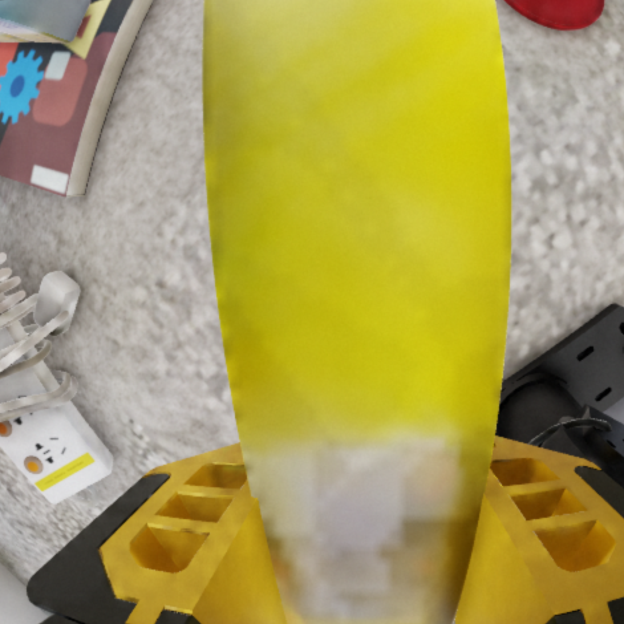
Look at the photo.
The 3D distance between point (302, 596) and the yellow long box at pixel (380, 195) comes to 3.0 in.
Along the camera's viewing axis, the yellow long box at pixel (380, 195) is 1.8 in out.
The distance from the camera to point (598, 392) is 8.9 in.
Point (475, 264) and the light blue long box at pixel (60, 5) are 12.1 in apart.
